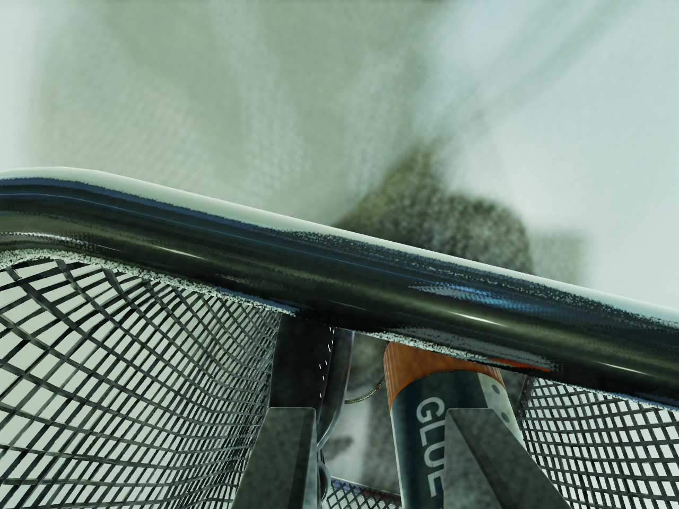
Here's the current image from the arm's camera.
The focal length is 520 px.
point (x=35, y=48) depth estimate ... 14.1 cm
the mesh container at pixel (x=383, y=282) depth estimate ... 2.8 cm
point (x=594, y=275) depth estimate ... 13.4 cm
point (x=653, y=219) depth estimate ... 13.1 cm
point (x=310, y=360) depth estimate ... 11.2 cm
